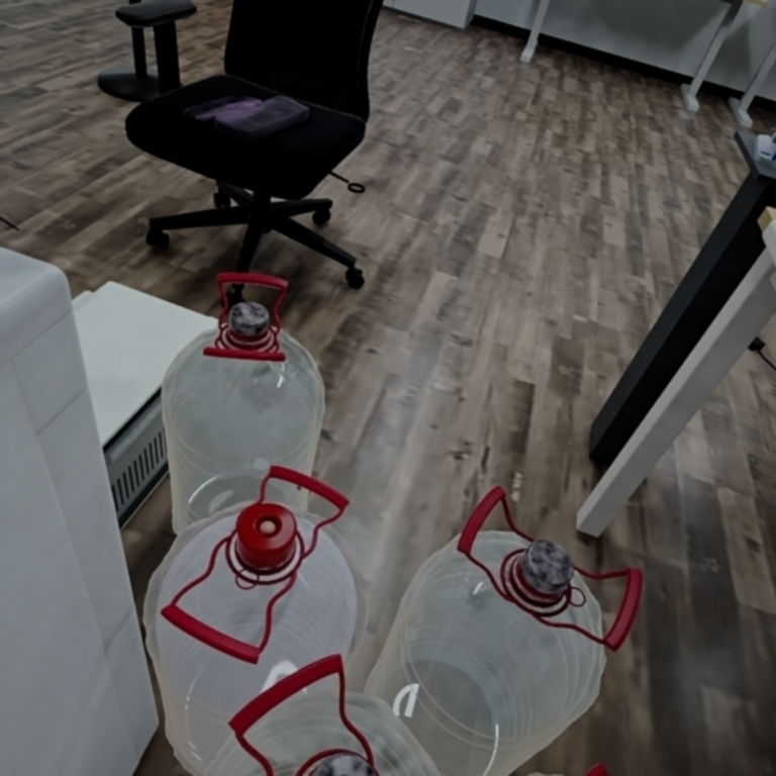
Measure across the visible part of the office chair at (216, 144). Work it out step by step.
Physical size ≈ 58.6 cm
Edge pixels: (132, 144), (359, 144)
Apparent size = 359 - 132 = 227 px
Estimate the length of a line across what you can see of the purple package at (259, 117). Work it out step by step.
Physical size ≈ 31.2 cm
Edge pixels: (189, 119), (307, 116)
Apparent size = √((307 - 189)² + (119 - 116)²) = 118 px
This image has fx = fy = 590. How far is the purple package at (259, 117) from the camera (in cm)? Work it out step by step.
Depth = focal length × physical size / apparent size = 590 × 31.2 / 118 = 156.0 cm
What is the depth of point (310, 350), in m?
1.64
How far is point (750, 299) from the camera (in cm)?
91.8
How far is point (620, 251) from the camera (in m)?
2.46
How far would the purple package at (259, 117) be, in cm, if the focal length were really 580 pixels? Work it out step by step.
Depth = focal length × physical size / apparent size = 580 × 31.2 / 118 = 153.4 cm
